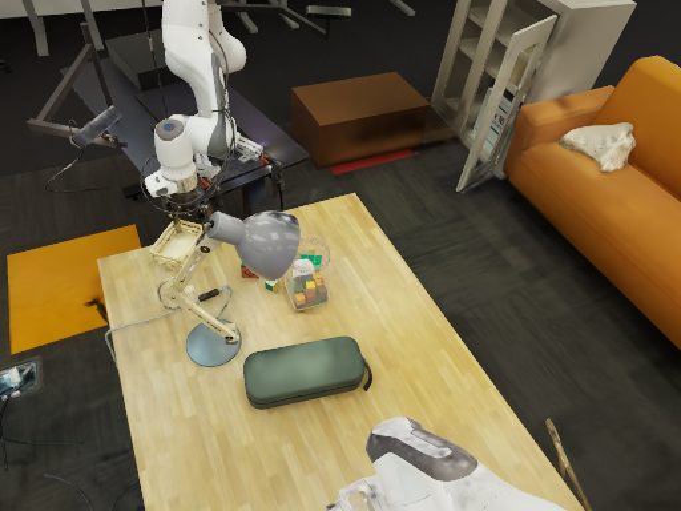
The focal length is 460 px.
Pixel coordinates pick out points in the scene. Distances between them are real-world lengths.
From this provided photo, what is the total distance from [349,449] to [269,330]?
1.291 ft

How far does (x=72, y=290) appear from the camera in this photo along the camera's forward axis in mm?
2174

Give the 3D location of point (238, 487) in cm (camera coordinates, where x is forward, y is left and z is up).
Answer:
(103.2, 23.1, -52.6)

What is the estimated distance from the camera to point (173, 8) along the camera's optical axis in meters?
1.082

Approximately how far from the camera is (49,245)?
2.339m

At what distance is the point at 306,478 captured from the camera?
1058mm

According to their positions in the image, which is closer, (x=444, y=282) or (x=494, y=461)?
(x=494, y=461)

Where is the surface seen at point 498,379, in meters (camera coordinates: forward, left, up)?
(2.071, -0.717, -0.566)

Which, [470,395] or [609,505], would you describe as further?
[609,505]

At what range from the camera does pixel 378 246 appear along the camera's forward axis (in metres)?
1.559

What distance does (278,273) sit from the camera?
3.047ft

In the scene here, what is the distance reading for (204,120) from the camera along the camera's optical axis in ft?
3.940

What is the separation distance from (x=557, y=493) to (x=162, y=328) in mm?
1099

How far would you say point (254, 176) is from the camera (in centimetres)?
173.8

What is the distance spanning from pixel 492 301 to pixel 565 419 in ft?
2.106

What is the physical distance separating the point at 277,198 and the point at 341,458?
1.867 m

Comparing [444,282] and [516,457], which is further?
[444,282]
